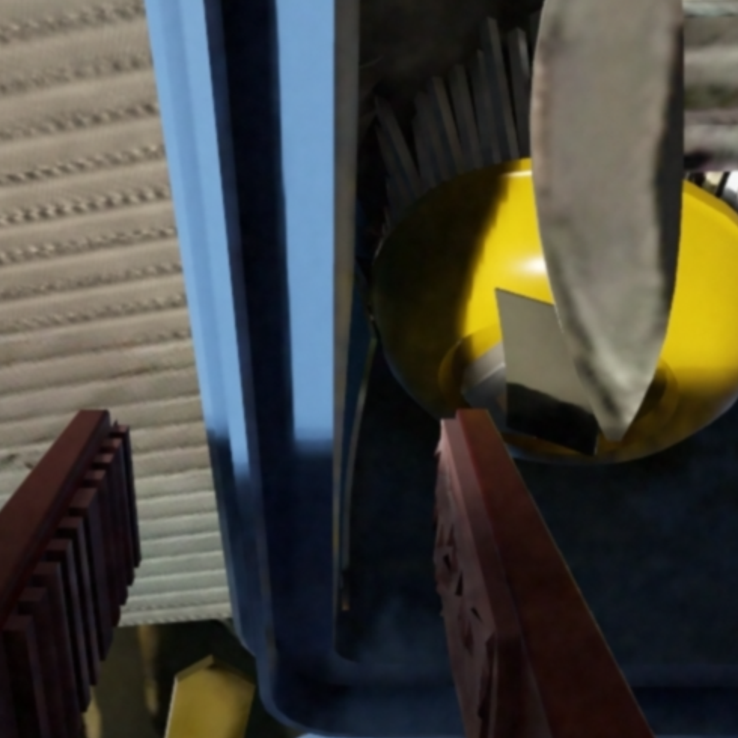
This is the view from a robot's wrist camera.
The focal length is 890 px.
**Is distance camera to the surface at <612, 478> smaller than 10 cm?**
no

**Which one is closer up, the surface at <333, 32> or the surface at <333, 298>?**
the surface at <333, 32>

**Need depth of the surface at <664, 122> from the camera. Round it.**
about 10 cm

